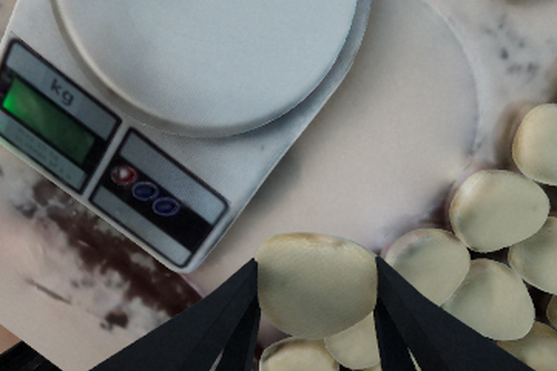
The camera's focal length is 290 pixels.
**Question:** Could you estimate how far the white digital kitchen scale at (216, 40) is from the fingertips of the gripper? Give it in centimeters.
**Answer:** 11.3 centimetres

